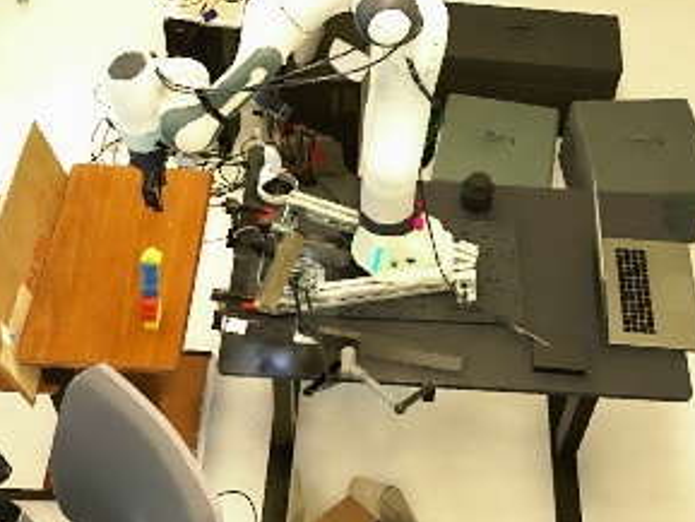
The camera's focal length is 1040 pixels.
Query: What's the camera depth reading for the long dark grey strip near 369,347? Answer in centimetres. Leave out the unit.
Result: 220
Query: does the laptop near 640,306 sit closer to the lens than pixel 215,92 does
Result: no
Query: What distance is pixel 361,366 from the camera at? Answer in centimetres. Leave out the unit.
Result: 218
